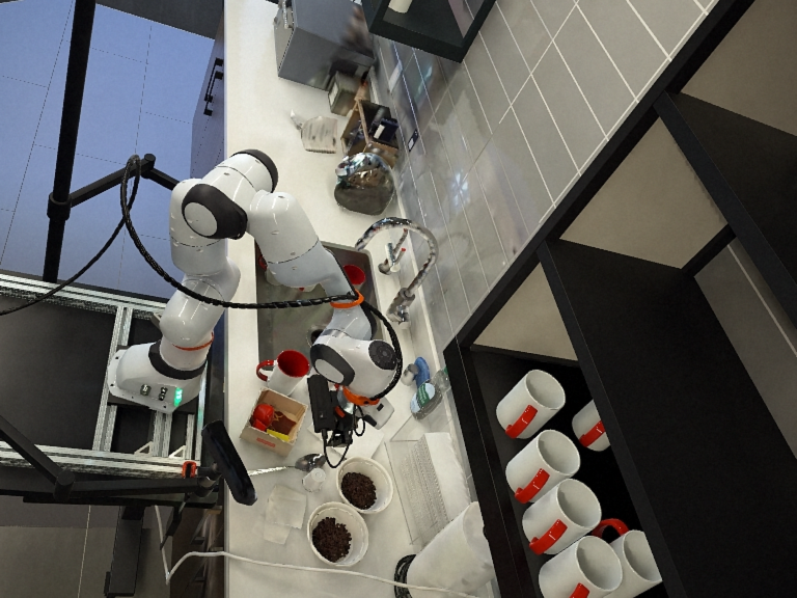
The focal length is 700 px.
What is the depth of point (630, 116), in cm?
99.2
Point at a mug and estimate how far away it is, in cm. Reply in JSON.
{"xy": [541, 386], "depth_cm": 126.1}
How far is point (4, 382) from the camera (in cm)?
163.8
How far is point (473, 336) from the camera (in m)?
1.312
